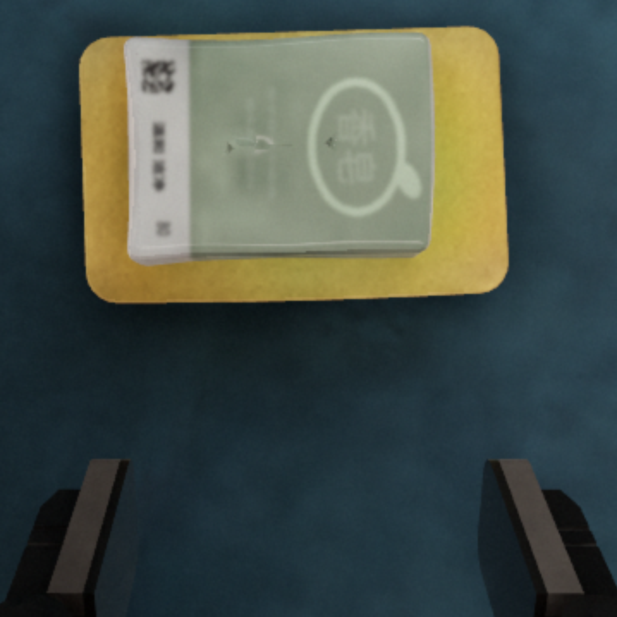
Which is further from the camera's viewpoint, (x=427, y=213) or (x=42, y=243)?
(x=42, y=243)

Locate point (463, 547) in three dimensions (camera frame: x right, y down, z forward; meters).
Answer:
(0.043, 0.067, 0.296)

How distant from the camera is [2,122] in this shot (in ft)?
0.962

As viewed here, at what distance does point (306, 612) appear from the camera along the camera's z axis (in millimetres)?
294

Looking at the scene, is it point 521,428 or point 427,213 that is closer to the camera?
point 427,213

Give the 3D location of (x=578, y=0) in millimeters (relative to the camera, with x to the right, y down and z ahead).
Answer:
(77, -88, 300)

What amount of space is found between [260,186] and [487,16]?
9.8 cm

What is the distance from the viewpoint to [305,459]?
294mm

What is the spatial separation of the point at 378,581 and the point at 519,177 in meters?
0.120

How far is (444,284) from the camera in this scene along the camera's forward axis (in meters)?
0.270

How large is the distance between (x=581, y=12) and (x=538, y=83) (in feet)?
0.078

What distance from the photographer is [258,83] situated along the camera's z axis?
24.6 cm

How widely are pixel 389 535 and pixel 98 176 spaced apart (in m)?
0.127

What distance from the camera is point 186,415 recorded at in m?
0.294

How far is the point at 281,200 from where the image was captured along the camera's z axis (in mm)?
245

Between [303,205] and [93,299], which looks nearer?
[303,205]

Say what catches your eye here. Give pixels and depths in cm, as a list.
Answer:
- green soap box [294, 146]: 24.6 cm

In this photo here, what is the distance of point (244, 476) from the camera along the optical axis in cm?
29.4
